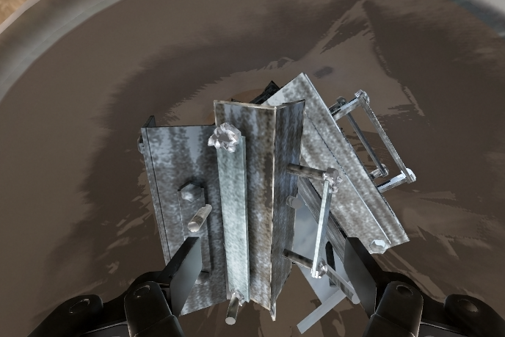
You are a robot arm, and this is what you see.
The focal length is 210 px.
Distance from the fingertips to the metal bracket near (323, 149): 0.078 metres.
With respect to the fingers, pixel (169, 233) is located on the left.
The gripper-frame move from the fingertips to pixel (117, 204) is 0.132 metres to the left, 0.007 metres up and 0.042 metres forward.
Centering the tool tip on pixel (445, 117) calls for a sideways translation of 0.112 metres to the right.
